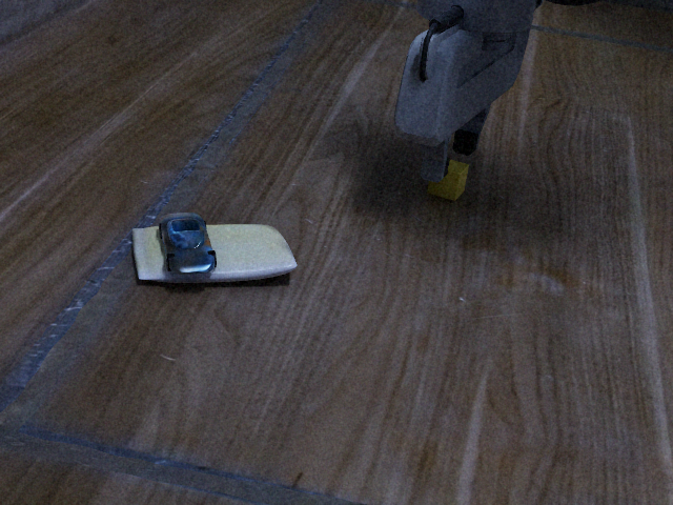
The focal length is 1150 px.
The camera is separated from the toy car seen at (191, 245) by 0.747 m.
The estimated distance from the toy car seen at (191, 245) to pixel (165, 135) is 0.258 m.
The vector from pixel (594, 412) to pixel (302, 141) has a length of 0.427 m.
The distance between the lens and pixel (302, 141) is 1.009 m.
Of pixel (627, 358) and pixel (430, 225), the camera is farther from pixel (430, 225).
